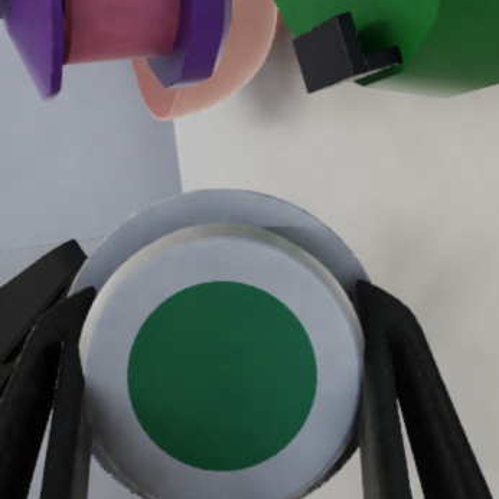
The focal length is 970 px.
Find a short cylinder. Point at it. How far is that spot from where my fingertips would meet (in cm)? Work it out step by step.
Where the fingertips would meet: pixel (225, 319), depth ≈ 13.7 cm
Short cylinder: pixel (227, 284), depth ≈ 12.2 cm
Forward = object depth − fingertip depth = 12.2 − 13.7 = -1.5 cm
Right of the fingertips ≈ 0.0 cm
Down from the fingertips ≈ -0.6 cm
Straight-line distance = √(forward² + right² + down²) = √((-1.5)² + 0.0² + (-0.6)²) = 1.6 cm
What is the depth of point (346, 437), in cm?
12.3
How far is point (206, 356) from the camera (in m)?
0.122
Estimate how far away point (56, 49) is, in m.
0.348
